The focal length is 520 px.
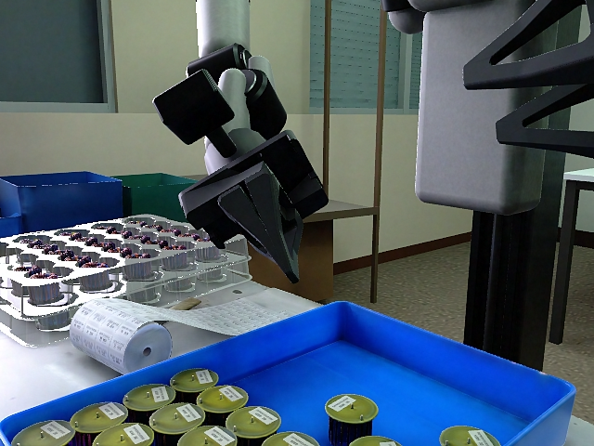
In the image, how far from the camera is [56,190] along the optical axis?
1.682 metres

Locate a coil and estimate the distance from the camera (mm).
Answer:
(85, 426), 332 mm

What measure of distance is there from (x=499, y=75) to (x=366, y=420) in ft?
0.739

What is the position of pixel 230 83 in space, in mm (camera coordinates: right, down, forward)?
(-57, -120, 447)

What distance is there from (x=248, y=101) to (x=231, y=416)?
255 millimetres

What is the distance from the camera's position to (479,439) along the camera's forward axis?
32.0cm

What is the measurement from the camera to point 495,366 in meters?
0.401

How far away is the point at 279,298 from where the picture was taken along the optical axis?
0.638 m

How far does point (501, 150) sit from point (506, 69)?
47.2cm

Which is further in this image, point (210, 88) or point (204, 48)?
point (204, 48)

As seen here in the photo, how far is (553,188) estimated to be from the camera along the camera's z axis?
0.829 metres

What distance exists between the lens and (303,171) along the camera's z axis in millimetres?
420

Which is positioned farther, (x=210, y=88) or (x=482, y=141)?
(x=482, y=141)

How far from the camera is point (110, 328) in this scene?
447 mm

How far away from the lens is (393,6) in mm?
817

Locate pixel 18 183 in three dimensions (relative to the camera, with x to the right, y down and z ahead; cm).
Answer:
(-105.3, -14.9, 196.4)

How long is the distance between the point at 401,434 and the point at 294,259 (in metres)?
0.145

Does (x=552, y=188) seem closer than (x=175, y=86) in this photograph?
No
